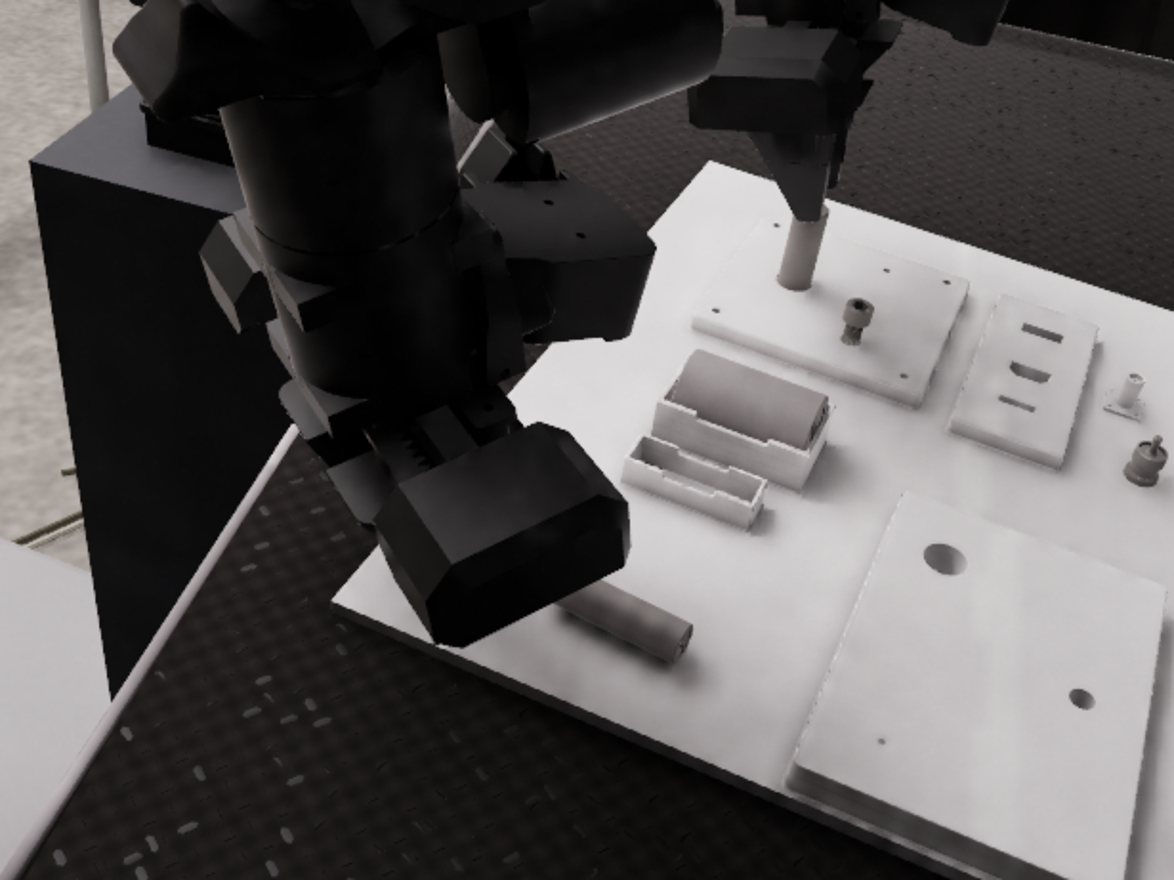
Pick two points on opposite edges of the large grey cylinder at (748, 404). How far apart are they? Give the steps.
True span ≈ 2.8 cm
Opposite edges: (738, 433), (760, 370)
Span in pixels = √((760 - 738)² + (433 - 370)²) = 67 px
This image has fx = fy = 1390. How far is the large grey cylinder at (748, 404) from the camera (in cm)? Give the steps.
Distance = focal length · true span / span in pixels = 1390 · 2.8 / 67 = 58.1 cm
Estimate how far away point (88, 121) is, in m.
0.72
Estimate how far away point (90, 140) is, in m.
0.71
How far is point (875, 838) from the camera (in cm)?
43.9
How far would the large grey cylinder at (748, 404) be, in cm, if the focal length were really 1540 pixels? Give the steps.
Distance = focal length · true span / span in pixels = 1540 · 2.8 / 67 = 64.4 cm
